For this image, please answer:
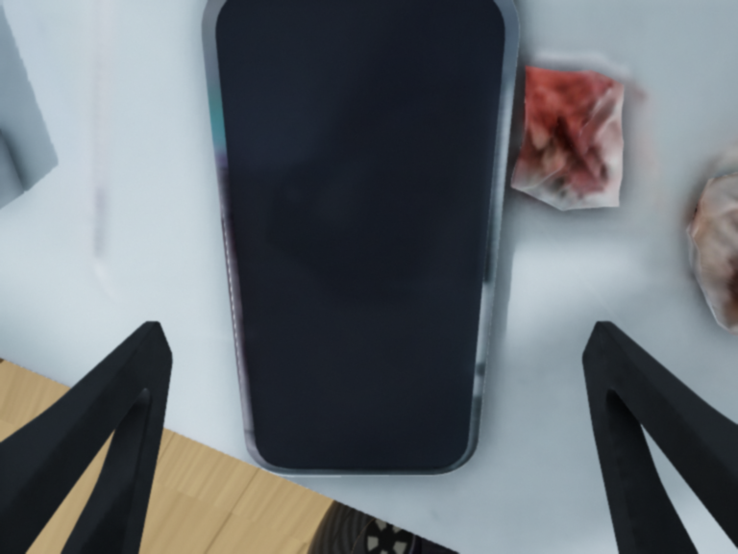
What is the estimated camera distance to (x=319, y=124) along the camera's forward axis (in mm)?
147

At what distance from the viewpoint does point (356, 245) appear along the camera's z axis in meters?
0.160

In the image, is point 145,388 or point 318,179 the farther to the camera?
point 318,179

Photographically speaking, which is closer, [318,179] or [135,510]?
[135,510]

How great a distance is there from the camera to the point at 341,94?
5.66 inches

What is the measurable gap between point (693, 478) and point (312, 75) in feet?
0.383

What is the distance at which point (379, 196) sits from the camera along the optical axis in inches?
6.09

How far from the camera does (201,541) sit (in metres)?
1.289

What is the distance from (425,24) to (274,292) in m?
0.082

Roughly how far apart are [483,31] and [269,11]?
0.052 m

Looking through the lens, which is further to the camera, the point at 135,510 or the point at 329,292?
the point at 329,292

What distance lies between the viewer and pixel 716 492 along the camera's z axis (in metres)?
0.088

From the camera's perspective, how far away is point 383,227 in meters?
0.158

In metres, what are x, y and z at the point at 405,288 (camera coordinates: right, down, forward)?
(0.011, 0.003, 0.166)

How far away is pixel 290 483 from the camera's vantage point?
48.12 inches

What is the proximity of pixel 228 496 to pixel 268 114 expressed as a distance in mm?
1237

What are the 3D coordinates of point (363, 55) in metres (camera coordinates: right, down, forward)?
(-0.001, -0.054, 0.140)
